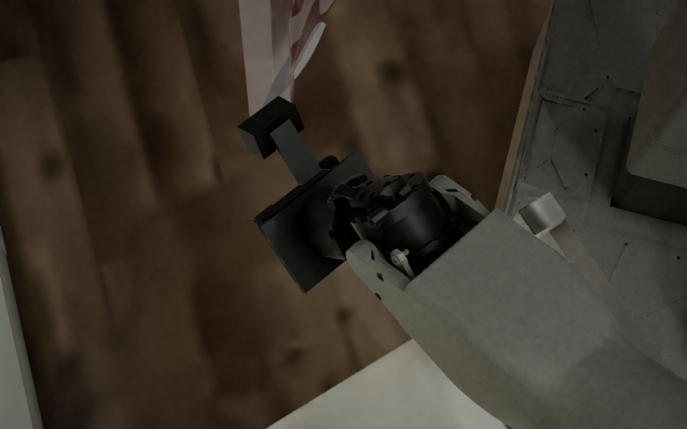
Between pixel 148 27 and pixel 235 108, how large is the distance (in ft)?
0.59

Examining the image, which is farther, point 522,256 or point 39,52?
point 39,52

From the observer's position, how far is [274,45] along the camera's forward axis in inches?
63.69

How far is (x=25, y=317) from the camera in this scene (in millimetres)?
1885

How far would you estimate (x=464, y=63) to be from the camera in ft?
6.59

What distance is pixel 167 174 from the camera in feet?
6.40

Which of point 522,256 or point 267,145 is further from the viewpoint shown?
point 267,145

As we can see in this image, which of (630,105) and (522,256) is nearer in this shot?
(522,256)

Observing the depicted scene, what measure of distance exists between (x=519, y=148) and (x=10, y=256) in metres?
0.72

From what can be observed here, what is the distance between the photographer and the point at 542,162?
5.597 feet

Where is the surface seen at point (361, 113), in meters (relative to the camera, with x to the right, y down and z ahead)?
(0.026, -0.146, 1.984)

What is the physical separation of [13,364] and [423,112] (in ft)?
2.20

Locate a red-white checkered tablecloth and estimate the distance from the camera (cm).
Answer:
(309,30), 155.3 cm

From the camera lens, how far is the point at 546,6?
204.0 cm

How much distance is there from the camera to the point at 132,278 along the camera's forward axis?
1.90 meters

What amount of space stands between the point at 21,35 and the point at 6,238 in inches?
12.12

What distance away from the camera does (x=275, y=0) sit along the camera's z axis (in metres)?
1.52

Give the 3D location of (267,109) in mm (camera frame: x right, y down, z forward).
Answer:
(-59, -81, 1058)
